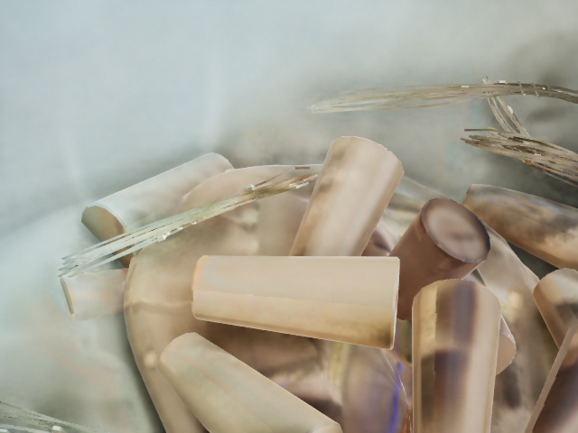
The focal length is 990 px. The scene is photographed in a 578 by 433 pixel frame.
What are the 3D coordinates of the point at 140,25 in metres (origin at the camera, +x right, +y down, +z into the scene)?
(-0.043, -0.055, 0.287)

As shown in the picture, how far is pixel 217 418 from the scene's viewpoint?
22.9cm

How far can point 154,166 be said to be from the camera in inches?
11.72

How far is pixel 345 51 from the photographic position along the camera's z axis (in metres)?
0.311

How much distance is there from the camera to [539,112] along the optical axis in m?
0.312

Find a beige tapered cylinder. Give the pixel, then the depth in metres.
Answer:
(361, 292), 0.223 metres

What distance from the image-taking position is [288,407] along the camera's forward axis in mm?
223

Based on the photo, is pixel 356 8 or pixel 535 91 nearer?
pixel 535 91

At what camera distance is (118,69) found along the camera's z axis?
0.941 feet

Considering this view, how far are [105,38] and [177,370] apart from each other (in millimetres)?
101

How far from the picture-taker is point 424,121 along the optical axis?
31.7 centimetres

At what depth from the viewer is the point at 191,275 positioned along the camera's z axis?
0.861ft

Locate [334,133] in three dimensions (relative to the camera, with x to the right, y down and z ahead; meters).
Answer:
(0.015, -0.026, 0.316)

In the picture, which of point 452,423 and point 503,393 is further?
point 503,393

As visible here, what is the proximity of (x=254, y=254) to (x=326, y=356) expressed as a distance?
3.6 centimetres

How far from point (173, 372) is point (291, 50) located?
0.115 m

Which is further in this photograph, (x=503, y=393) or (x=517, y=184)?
(x=517, y=184)

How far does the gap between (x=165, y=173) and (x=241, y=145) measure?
0.031 meters
